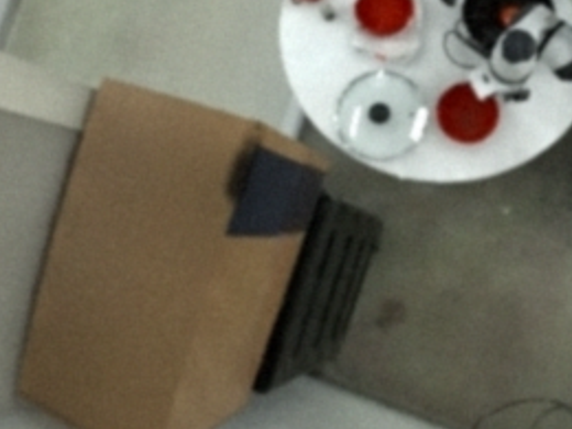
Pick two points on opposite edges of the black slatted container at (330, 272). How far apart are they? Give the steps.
True size ≈ 51.7 cm
Opposite edges: (292, 380), (354, 206)
Apparent size = √((354 - 292)² + (380 - 206)²) = 185 px
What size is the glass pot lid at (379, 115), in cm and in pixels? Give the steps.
True size ≈ 24.6 cm
Opposite edges: (334, 115), (426, 115)
Apparent size = 426 - 334 = 92 px
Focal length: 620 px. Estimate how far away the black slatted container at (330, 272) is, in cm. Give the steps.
Distance from the camera = focal length × true size / apparent size = 620 × 51.7 / 185 = 173.3 cm
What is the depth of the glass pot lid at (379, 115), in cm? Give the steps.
Distance from the camera = focal length × true size / apparent size = 620 × 24.6 / 92 = 165.8 cm
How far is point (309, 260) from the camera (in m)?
1.488
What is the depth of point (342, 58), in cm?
164.0
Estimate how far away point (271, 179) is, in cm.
112.1
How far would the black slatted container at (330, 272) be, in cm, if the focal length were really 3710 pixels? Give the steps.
Distance from the camera = focal length × true size / apparent size = 3710 × 51.7 / 185 = 1036.8 cm
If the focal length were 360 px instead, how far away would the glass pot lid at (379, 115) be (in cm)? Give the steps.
Distance from the camera = focal length × true size / apparent size = 360 × 24.6 / 92 = 96.3 cm
